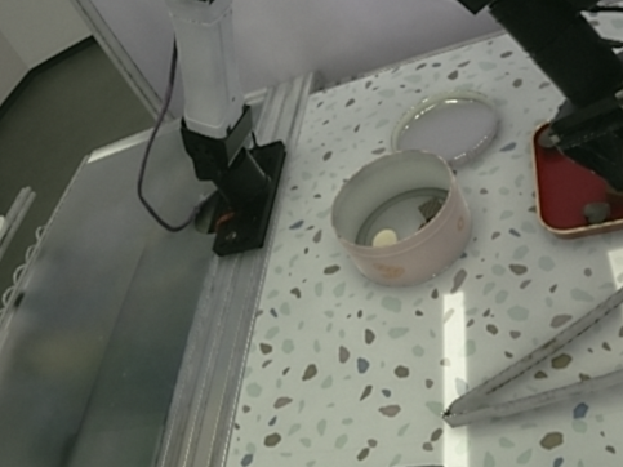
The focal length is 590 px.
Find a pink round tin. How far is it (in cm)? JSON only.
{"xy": [385, 201], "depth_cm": 68.4}
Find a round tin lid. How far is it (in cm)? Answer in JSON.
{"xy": [461, 138], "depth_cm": 72.0}
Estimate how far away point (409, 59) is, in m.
0.925
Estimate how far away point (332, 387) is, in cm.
53.2
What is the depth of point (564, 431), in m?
0.414
